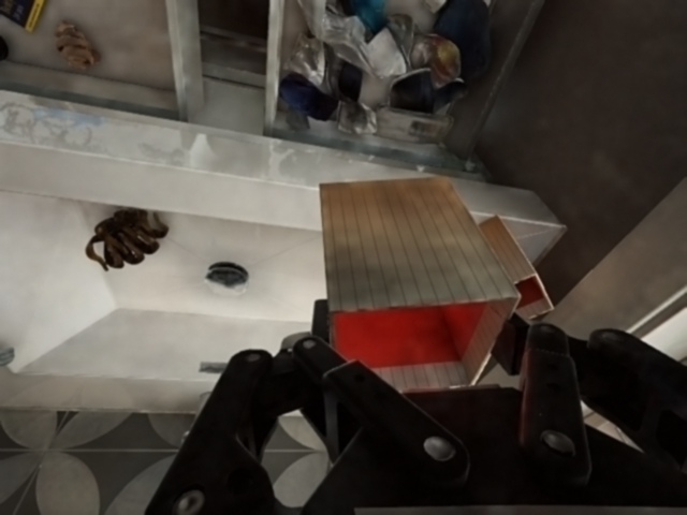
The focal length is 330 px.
From where the camera sits, does the point at <435, 135> lie nearer than the point at <16, 204>? (yes/no)
No
Is it the crumpled silvery wrapper at <303, 54> or the silvery grey packet at <350, 119> that's closer to the camera?
crumpled silvery wrapper
What's the distance from my viewpoint to the tan hair clip at <83, 55>? Measure in mm.
405
Is the point at <417, 424> less than 200 mm from the camera? (yes/no)
Yes
Where along the depth axis is the point at <440, 495>, counting from the camera? Measure in mm.
65
checking depth order, the point at <93, 468> or the point at <467, 49> nearer the camera?
point at <467, 49>
What is the distance between the crumpled silvery wrapper at <303, 54> and the tan hair clip at <83, 55>, measured point to point? Measure in mm.
265
